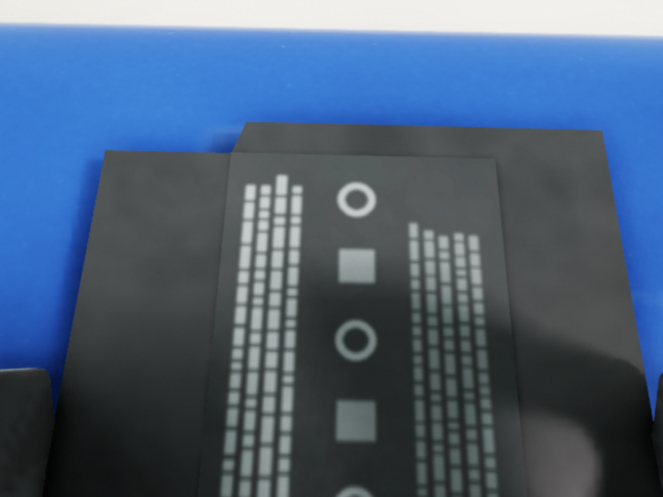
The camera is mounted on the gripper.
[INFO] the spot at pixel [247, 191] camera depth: 95 mm
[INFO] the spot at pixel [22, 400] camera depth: 73 mm
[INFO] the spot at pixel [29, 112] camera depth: 113 mm
